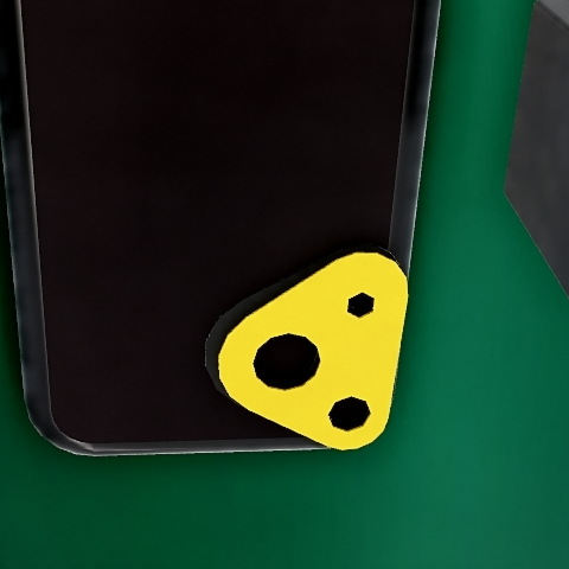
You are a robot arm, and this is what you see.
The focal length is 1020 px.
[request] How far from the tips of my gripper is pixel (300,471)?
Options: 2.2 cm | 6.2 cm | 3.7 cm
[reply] 6.2 cm
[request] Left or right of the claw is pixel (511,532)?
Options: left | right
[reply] right
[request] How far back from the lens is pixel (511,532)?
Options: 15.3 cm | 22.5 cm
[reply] 15.3 cm
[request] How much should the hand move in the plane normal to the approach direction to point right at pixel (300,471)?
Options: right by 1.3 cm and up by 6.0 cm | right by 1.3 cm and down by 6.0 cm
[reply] right by 1.3 cm and down by 6.0 cm
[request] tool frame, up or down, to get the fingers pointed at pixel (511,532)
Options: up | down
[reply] down
